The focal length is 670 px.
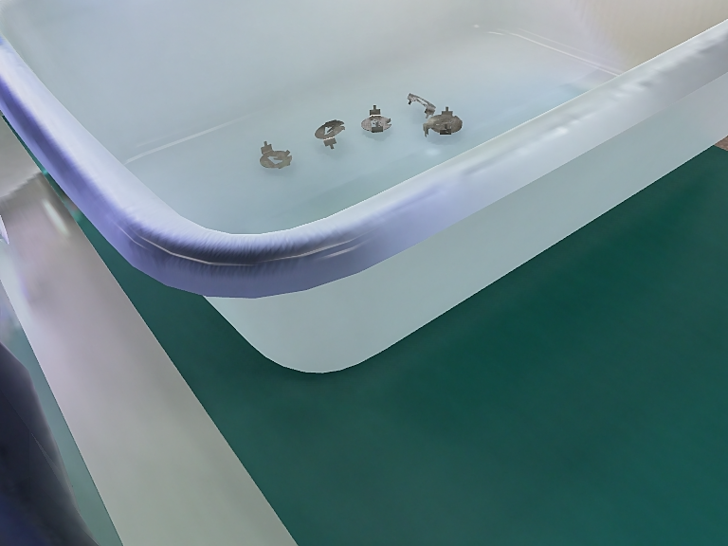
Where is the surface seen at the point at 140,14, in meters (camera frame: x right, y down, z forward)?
(-0.121, -0.141, 0.365)

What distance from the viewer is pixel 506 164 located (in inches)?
7.04

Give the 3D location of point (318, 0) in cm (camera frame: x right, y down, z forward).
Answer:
(-2.8, -17.2, 42.4)

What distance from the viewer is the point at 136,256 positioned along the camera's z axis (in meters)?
0.166

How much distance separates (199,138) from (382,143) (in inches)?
4.31

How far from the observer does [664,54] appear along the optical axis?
22.1 cm

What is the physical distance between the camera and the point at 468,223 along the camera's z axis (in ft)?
0.716

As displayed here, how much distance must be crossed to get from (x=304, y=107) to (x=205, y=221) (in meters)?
0.125

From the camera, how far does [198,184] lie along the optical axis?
0.360 m

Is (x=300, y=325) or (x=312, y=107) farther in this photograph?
(x=312, y=107)

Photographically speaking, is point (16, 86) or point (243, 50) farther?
point (243, 50)

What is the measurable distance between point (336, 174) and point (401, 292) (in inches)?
5.88

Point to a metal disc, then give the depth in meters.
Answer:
(328,141), 0.369 meters

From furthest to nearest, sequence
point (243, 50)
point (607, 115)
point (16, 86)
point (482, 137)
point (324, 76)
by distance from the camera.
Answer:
point (324, 76) → point (243, 50) → point (482, 137) → point (16, 86) → point (607, 115)

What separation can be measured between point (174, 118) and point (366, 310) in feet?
0.769

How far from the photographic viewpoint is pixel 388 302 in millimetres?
223

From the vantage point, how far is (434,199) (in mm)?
169

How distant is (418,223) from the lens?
16.5cm
